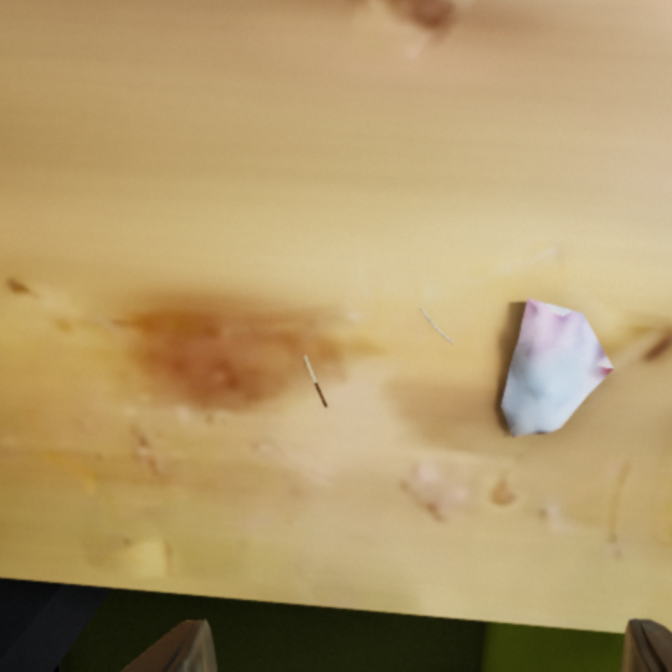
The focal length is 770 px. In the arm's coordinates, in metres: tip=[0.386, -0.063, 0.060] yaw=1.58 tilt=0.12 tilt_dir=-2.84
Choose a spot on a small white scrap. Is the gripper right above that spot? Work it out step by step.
Small white scrap: at (541, 377)
Spot straight below the gripper: (435, 329)
Error right in the picture: about 0.033 m
Error up in the picture: about -0.012 m
Picture right, in the arm's axes = (cos(yaw), sin(yaw)) = (cos(1.58), sin(1.58)) = (-0.009, 1.000)
Picture up, in the arm's axes = (-sin(yaw), cos(yaw)) = (-1.000, -0.009)
Move = error right * picture right + error up * picture up = 0.033 * (-0.009, 1.000) + (-0.012) * (-1.000, -0.009) = (0.012, 0.033) m
Target = tip + move = (0.386, -0.063) + (0.012, 0.033) = (0.398, -0.030) m
Length of the move = sqrt(0.012^2 + 0.033^2) = 0.035 m
Lined up (within 0.02 m)? 0.035 >= 0.02, so no
